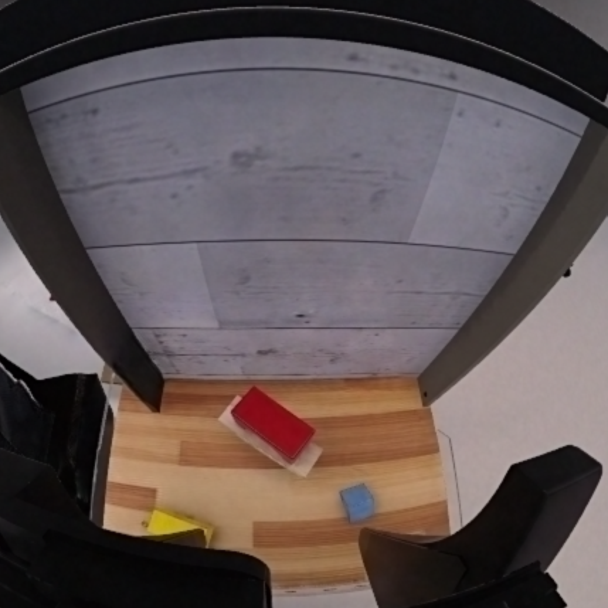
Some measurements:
Where's pixel <360, 488> relative to the claw, left or right?
=> right
Where's pixel <415, 481> relative to the claw, left or right?
=> right
Where's pixel <255, 540> relative to the claw, left or right?
=> left
Estimate how much forward motion is left before the fingertips come level with pixel <360, 488>. [centimetres] Number only.
=> 16.4
